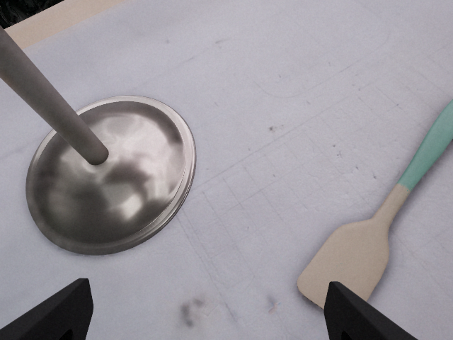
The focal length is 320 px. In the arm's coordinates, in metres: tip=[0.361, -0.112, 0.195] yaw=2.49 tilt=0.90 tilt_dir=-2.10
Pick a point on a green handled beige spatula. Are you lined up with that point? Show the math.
Green handled beige spatula: at (361, 263)
Going straight down, the gripper lands at: (238, 311)
Offset right in the picture ≈ 0.082 m
Offset up in the picture ≈ 0.029 m
Picture right, in the arm's axes = (cos(yaw), sin(yaw)) = (cos(2.49), sin(2.49)) = (-0.795, 0.606)
Picture up, in the arm's axes = (-sin(yaw), cos(yaw)) = (-0.606, -0.795)
Move = offset right × picture right + offset up × picture up = 0.082 × (-0.795, 0.606) + 0.029 × (-0.606, -0.795) = (-0.083, 0.027) m
Target = tip + move = (0.361, -0.112) + (-0.083, 0.027) = (0.278, -0.085) m
Length of the move = √((-0.083)² + 0.027²) = 0.087 m
Lined up (within 0.02 m)? 0.087 ≥ 0.02, so no
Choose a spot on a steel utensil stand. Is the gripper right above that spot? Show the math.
Steel utensil stand: at (90, 157)
Going straight down, the gripper lands at: (238, 311)
Offset right in the picture ≈ -0.108 m
Offset up in the picture ≈ 0.105 m
Picture right, in the arm's axes = (cos(yaw), sin(yaw)) = (cos(2.49), sin(2.49)) = (-0.795, 0.606)
Picture up, in the arm's axes = (-sin(yaw), cos(yaw)) = (-0.606, -0.795)
Move = offset right × picture right + offset up × picture up = -0.108 × (-0.795, 0.606) + 0.105 × (-0.606, -0.795) = (0.022, -0.149) m
Target = tip + move = (0.361, -0.112) + (0.022, -0.149) = (0.383, -0.261) m
Length of the move = √(0.022² + (-0.149)²) = 0.151 m
Lined up (within 0.02 m)? 0.151 ≥ 0.02, so no
